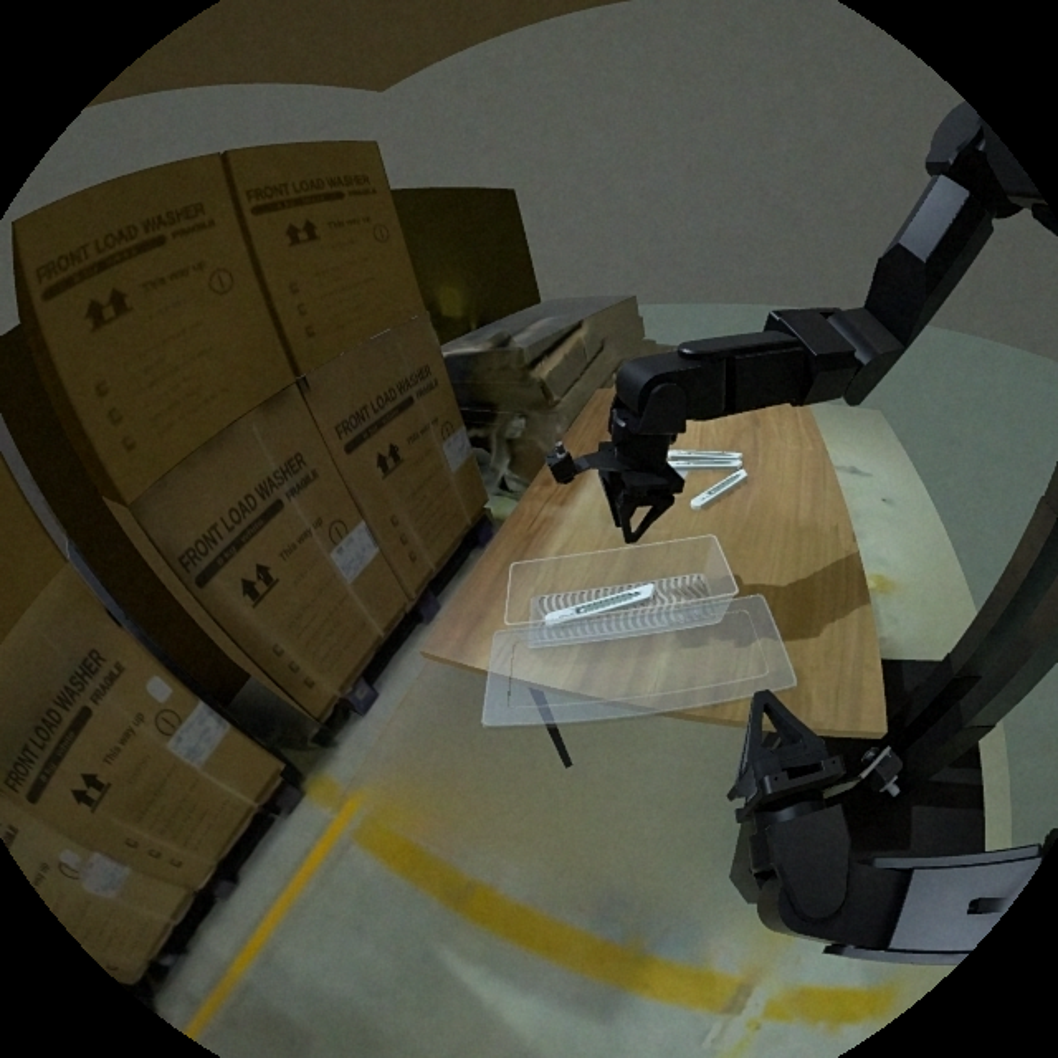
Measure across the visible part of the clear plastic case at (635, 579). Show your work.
True size ≈ 29.3 cm
Edges: (507, 598), (728, 566)
Apparent size = √((728 − 507)² + (598 − 566)²) = 223 px
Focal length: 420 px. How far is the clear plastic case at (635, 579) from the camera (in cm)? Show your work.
Depth = focal length × true size ÷ apparent size = 420 × 29.3 ÷ 223 = 55.2 cm
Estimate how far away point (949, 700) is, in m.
0.43
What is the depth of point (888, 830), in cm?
47.5
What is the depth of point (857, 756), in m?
0.63
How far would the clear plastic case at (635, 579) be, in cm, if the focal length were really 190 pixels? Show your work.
Depth = focal length × true size ÷ apparent size = 190 × 29.3 ÷ 223 = 25.0 cm
